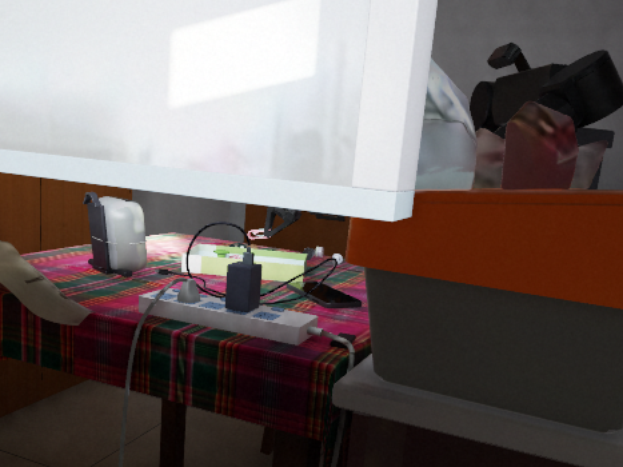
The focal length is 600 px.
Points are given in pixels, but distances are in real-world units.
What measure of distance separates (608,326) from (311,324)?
398 millimetres

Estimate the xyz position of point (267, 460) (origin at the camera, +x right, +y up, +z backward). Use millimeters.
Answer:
(-143, -762, -1936)

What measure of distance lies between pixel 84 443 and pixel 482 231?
177.8 centimetres

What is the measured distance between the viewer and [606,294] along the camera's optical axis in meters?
0.568

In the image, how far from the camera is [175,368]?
2.706 ft

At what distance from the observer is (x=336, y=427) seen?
2.502 feet

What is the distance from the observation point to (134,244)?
1129 millimetres

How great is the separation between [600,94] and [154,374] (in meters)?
0.964

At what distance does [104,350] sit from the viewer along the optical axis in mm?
870

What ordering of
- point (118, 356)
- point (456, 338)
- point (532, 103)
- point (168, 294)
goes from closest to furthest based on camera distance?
point (456, 338)
point (532, 103)
point (118, 356)
point (168, 294)

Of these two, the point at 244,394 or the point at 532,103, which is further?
the point at 244,394

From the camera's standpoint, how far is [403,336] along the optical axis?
670mm

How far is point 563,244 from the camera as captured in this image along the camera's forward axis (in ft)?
1.910

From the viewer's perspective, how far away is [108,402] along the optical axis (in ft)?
7.501

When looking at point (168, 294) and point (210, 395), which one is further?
point (168, 294)

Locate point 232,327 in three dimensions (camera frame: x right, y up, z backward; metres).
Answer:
(-0.110, -0.135, -0.840)

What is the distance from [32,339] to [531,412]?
73.4cm
